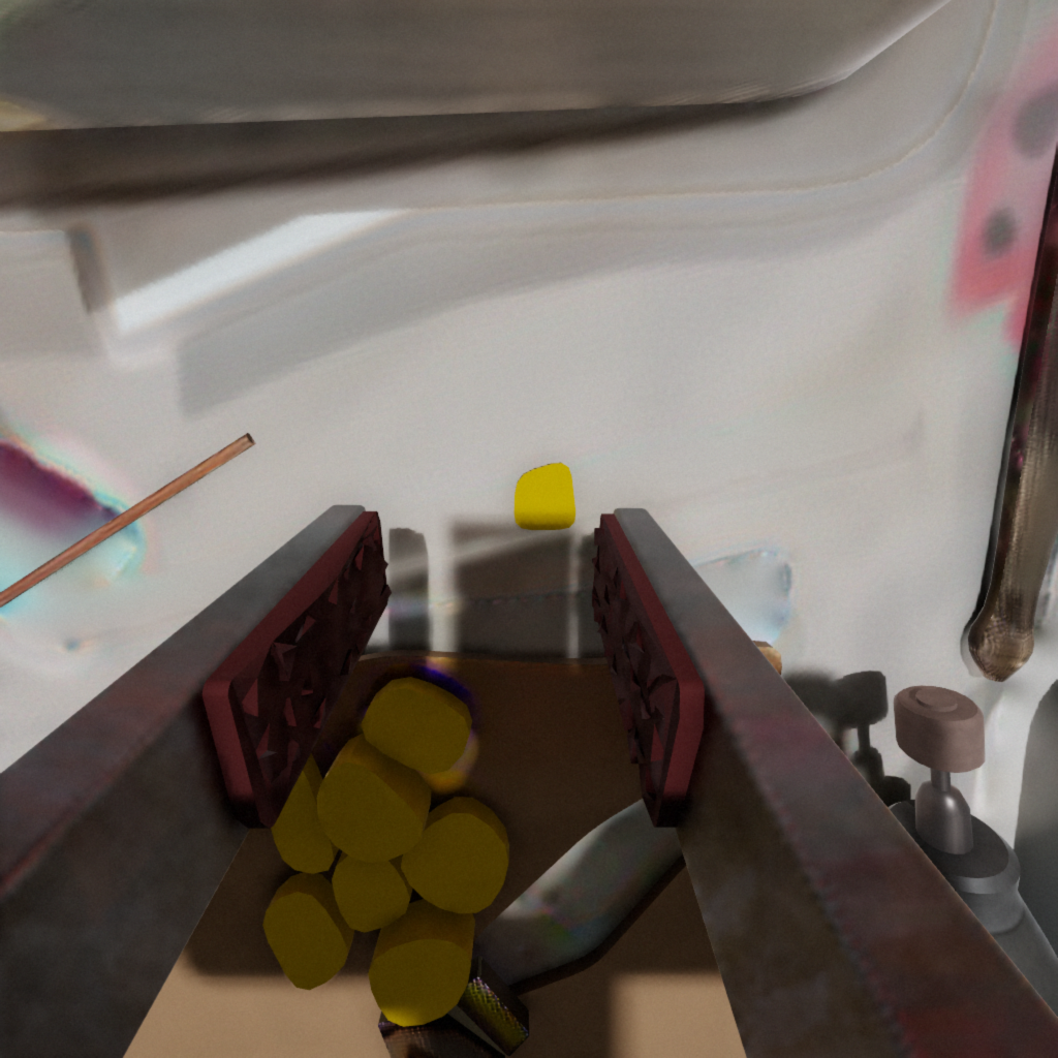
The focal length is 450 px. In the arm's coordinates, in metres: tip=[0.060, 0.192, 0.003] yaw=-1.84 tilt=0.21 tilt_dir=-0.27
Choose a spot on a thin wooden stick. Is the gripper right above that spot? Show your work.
Thin wooden stick: pixel (11, 590)
Going straight down, the gripper lands at: (499, 526)
Error right in the image ≈ -0.109 m
Error up in the image ≈ -0.015 m
Image right, in the arm's axes = (cos(yaw), sin(yaw)) = (cos(-1.84), sin(-1.84)) = (-0.266, -0.964)
Image up, in the arm's axes = (-sin(yaw), cos(yaw)) = (0.964, -0.266)
Move = error right × image right + error up × image up = -0.109 × (-0.266, -0.964) + (-0.015) × (0.964, -0.266) = (0.015, 0.109) m
New position = tip + move = (0.060, 0.192) + (0.015, 0.109) = (0.075, 0.301) m
Distance to move = √(0.015² + 0.109²) = 0.110 m
Lined up (within 0.02 m)? 0.110 ≥ 0.02, so no
